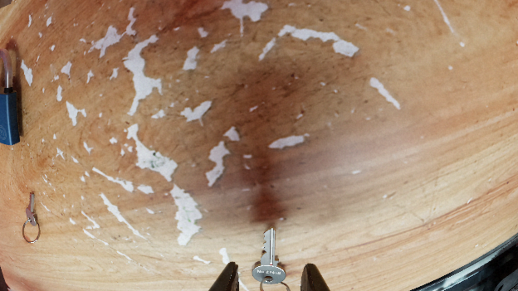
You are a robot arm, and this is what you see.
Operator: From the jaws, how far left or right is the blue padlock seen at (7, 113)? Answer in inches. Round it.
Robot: 7in left
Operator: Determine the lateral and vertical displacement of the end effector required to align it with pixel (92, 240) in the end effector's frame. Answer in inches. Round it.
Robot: 5in left; 1in down
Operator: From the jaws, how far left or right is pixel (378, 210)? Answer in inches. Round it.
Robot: 2in right
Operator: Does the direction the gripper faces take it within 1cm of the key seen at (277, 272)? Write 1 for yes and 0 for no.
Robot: 0
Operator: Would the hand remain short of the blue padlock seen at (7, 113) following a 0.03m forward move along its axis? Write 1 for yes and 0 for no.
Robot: 0
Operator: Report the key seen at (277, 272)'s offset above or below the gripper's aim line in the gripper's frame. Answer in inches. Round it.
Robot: 1in down
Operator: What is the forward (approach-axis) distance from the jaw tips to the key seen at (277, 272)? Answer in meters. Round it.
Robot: about 0.02m
